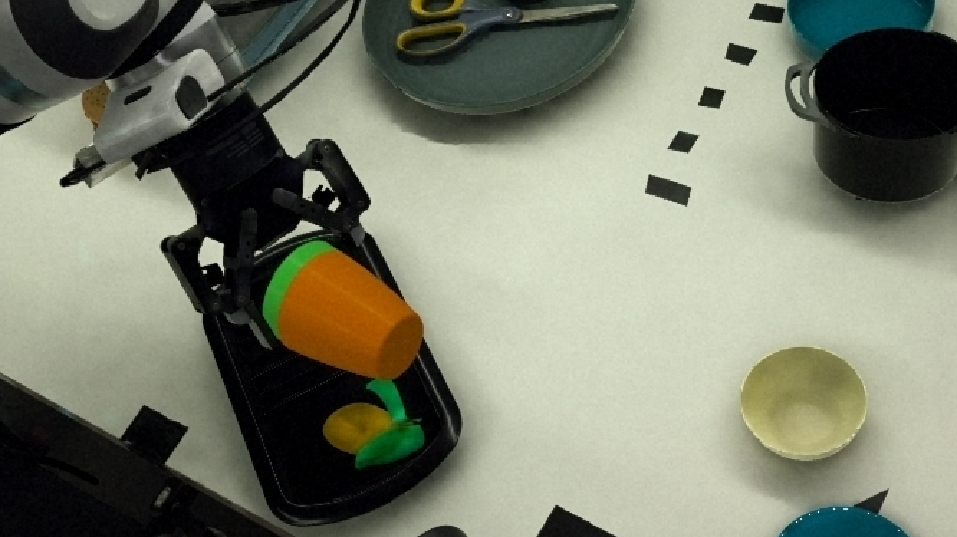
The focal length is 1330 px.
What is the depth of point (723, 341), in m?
0.97
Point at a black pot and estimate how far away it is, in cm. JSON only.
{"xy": [874, 83], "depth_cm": 102.9}
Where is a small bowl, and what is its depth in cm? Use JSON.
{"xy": [796, 381], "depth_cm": 92.1}
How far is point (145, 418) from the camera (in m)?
1.06
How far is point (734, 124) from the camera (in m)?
1.07
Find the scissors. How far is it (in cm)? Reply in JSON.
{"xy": [469, 16], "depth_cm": 120.2}
